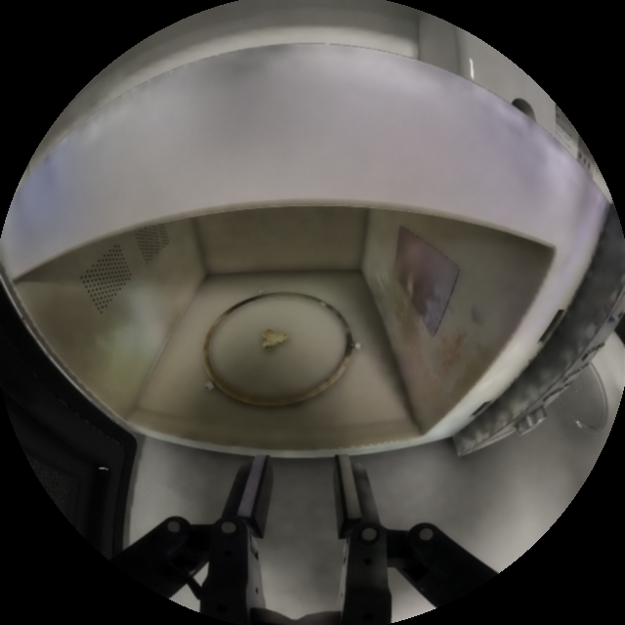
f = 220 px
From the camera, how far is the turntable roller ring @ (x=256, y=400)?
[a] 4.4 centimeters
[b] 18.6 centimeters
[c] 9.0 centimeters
b
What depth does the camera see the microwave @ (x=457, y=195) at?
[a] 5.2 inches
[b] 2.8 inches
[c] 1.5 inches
c
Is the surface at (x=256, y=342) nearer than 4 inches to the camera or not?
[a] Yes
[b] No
b
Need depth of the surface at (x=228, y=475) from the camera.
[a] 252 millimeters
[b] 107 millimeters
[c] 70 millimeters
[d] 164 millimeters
d
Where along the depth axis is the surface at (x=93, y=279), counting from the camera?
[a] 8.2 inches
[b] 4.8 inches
b
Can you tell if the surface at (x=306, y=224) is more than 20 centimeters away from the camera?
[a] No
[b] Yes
b
